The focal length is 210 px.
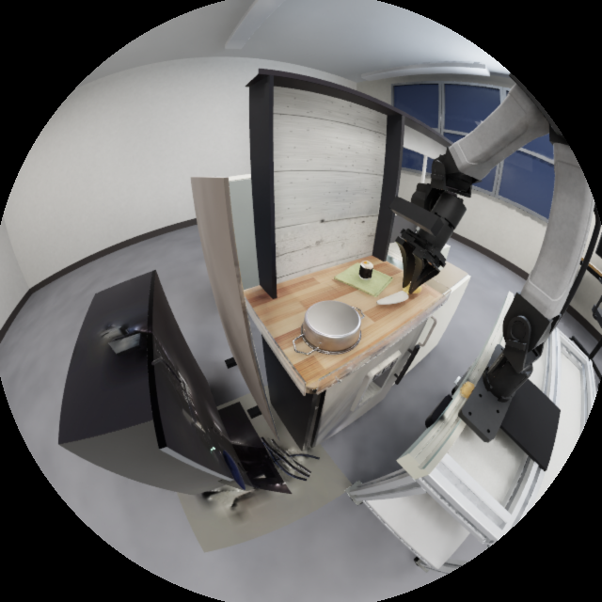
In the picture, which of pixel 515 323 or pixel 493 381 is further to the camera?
pixel 493 381

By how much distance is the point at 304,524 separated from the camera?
0.386m

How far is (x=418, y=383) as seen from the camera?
2.605 ft

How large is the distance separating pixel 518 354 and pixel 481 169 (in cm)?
27.5

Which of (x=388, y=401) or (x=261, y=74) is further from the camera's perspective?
(x=388, y=401)

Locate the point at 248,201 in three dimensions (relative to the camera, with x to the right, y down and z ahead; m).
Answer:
(-0.225, -0.429, 0.837)

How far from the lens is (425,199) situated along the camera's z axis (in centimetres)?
33.5

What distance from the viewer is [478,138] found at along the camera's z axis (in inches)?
6.64

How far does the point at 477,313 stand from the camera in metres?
1.159

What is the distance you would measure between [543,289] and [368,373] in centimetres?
35.0

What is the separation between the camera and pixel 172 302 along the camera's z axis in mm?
1249

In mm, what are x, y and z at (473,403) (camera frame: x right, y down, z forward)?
(233, 139, 198)

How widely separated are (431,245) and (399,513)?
597mm

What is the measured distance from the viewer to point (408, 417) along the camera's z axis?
673mm

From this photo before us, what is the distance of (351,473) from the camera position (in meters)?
0.524

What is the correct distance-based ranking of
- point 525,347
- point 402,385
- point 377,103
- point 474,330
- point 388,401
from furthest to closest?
1. point 474,330
2. point 402,385
3. point 388,401
4. point 377,103
5. point 525,347

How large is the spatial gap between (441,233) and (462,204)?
72 mm
